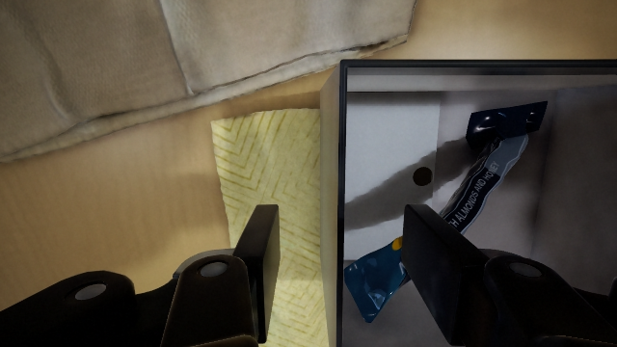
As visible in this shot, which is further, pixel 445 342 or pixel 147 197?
pixel 147 197

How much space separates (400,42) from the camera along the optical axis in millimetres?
182

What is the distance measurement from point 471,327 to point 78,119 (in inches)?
9.05

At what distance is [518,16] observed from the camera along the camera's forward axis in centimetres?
18.2

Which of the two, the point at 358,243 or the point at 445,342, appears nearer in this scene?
the point at 445,342

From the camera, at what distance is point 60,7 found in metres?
0.17

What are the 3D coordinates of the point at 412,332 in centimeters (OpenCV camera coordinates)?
(5.0, 7.6, 13.9)

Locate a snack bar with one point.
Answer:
[474, 187]

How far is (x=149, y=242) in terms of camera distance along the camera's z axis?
8.43 inches

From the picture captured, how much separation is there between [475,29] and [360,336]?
19.3 cm

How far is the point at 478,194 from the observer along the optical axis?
0.464 feet

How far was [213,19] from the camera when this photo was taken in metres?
0.17

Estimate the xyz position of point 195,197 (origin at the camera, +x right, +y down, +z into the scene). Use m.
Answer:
(-0.081, 0.017, 0.207)

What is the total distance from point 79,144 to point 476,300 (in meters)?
0.24

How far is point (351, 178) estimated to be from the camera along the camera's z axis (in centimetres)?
19.1

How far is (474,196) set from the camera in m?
0.14

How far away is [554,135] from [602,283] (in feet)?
0.29

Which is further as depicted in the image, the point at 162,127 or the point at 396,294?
the point at 162,127
